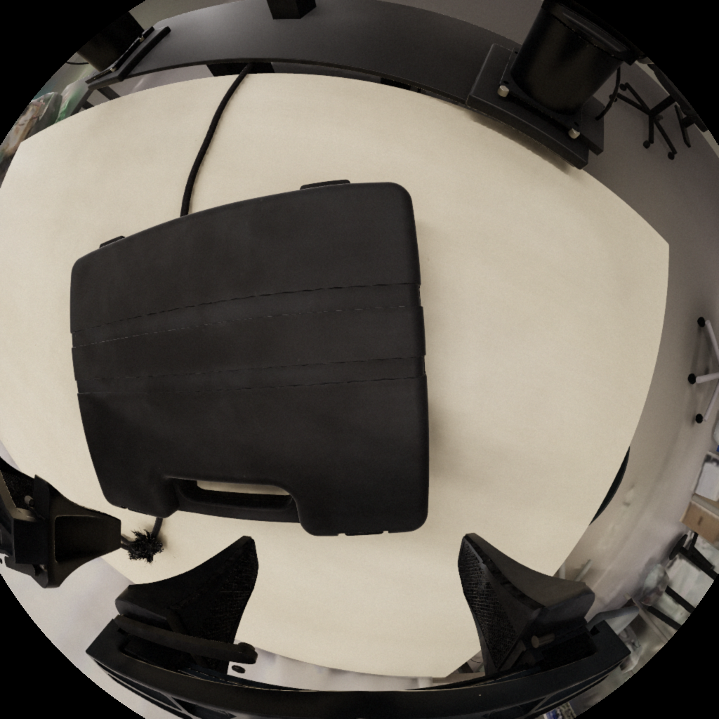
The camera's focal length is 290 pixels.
Query: how about the black case located at (251,305), is it farther than 8 centimetres from the camera
Result: Yes.
Query: Tell me how far into the scene the black cord located at (185,207) sits, measured from the camera. Reply in plain English.
Result: In camera coordinates, the black cord located at (185,207) has a depth of 19.5 centimetres.
Query: Depth of the spot at (306,110) from the viewer? Reply in plain English.
Result: Measured from the camera, the spot at (306,110) is 19.0 centimetres away.
Query: Say which is nearer to the lens: the spot at (160,442) or the spot at (494,349). Reply in plain English.
Result: Between the spot at (160,442) and the spot at (494,349), the lens is nearest to the spot at (160,442).
Query: What is the distance between the camera and the spot at (70,357)? Reply in plain English.
Result: The spot at (70,357) is at a depth of 22.1 centimetres.
Query: Distance of the spot at (462,99) from the lens? Reply in plain English.
Result: The scene depth at the spot at (462,99) is 16.8 centimetres.
Query: Tell me the distance from the camera to the spot at (405,376). Reply in plain English.
Result: The distance between the lens and the spot at (405,376) is 14.8 centimetres.
